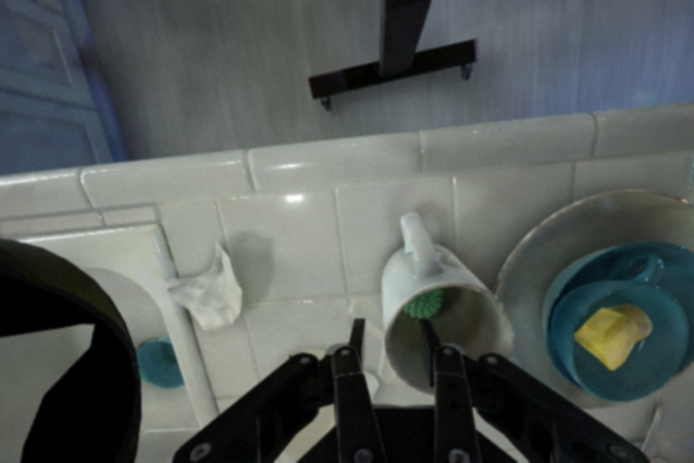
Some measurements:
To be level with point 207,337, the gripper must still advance 99 mm.
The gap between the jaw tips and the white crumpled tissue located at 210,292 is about 184 mm.
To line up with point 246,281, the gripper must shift left.
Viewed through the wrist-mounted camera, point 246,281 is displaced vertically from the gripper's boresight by 7 mm up.
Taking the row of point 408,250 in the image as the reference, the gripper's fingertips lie below it.
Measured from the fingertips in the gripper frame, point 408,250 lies 17 mm right, 44 mm up and 60 mm forward.
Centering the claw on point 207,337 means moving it 192 mm left and 57 mm down.
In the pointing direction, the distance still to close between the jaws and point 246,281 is 91 mm.
